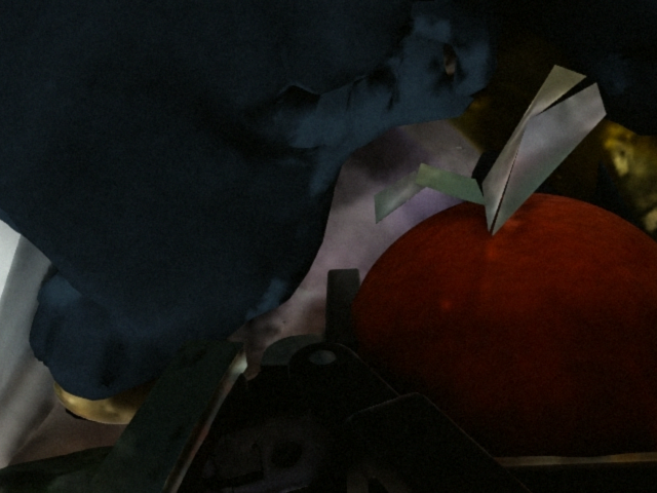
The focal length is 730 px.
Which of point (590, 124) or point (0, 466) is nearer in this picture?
point (590, 124)

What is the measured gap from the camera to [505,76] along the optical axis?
0.148 meters

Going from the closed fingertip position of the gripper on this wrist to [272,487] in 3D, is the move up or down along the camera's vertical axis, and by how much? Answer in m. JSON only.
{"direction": "down", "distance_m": 0.030}

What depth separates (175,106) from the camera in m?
0.129

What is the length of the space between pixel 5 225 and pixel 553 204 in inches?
3.87

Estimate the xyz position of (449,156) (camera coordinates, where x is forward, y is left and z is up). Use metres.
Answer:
(0.206, -0.034, 0.026)

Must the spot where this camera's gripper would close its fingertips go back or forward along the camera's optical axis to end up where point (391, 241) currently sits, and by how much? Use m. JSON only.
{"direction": "forward", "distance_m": 0.054}

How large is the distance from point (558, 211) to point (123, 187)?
0.258 feet

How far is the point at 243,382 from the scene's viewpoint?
0.385 ft

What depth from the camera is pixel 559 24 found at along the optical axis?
0.451ft

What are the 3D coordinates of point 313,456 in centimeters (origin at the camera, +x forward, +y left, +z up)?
(12.3, 0.3, -3.6)

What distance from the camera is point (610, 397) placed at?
109 millimetres

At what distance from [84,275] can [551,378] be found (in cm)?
8.2

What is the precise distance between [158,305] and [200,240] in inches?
0.62

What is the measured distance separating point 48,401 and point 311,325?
85mm

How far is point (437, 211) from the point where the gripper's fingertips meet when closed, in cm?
5.5

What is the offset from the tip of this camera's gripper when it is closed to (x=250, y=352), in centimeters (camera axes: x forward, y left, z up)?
(2.9, 6.0, -1.9)

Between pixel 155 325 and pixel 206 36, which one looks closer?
pixel 206 36

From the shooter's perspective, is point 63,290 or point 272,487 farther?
point 63,290

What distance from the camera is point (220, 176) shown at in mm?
145

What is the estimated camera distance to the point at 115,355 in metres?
0.157

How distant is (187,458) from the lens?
0.098 meters

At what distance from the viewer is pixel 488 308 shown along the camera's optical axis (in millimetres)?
116

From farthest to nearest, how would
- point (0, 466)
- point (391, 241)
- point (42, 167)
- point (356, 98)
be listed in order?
point (391, 241), point (0, 466), point (356, 98), point (42, 167)

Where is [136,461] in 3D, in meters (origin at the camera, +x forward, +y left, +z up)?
(0.094, 0.025, -0.028)

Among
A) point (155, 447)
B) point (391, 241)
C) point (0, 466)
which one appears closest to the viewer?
point (155, 447)

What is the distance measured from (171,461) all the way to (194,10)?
0.231ft
